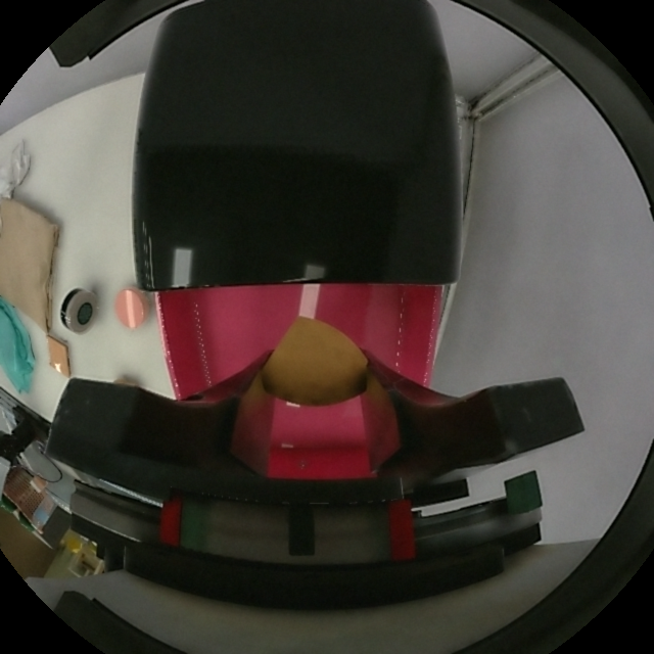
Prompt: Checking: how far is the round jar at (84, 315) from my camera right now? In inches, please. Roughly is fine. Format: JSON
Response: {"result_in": 11}

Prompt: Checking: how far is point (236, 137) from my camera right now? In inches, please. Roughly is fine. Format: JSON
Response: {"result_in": 4}

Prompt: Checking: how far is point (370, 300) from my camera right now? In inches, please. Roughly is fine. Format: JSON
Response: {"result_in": 7}

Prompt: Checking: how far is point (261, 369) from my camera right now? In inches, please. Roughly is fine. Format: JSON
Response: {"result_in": 4}

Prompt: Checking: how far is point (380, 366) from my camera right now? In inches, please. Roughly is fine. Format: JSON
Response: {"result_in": 5}

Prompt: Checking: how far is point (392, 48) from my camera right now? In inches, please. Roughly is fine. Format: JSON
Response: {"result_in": 3}

